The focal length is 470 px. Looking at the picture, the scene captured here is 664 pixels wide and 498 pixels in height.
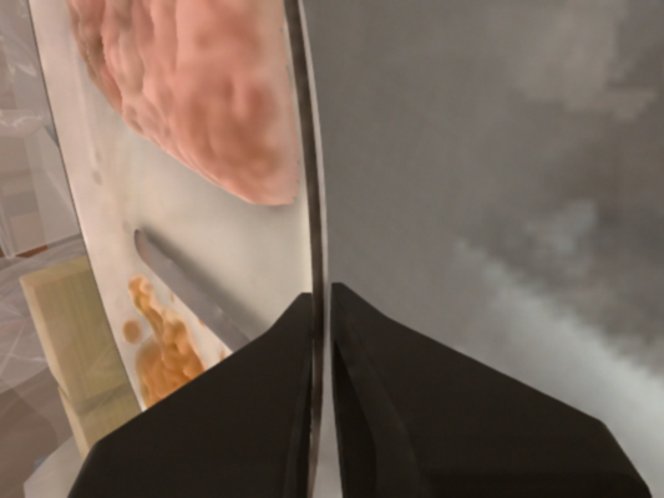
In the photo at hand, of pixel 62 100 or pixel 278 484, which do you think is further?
pixel 62 100

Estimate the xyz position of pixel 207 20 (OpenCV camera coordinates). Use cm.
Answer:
(-2.8, -5.1, 10.4)

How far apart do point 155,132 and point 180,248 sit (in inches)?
2.80

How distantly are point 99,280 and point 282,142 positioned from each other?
0.189 m

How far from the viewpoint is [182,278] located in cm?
19.3

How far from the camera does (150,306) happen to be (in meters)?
0.247

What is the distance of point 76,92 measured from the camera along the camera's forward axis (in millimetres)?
210

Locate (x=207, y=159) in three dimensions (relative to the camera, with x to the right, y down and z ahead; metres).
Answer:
(-0.033, -0.024, 0.124)

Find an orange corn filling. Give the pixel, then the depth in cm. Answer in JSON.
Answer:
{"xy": [157, 372], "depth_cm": 24.6}

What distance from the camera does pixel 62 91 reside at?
0.211 m

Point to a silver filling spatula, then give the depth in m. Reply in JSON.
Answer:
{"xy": [173, 279], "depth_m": 0.202}

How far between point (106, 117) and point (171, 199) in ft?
0.183

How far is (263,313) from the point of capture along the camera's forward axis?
16.3 cm

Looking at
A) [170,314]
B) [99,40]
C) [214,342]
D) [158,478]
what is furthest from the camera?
[170,314]

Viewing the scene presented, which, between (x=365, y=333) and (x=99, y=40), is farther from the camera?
(x=99, y=40)

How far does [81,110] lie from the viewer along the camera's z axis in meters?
0.214

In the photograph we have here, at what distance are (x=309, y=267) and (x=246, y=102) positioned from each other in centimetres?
4.3

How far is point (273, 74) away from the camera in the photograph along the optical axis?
10.7cm

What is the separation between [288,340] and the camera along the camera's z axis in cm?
7.7
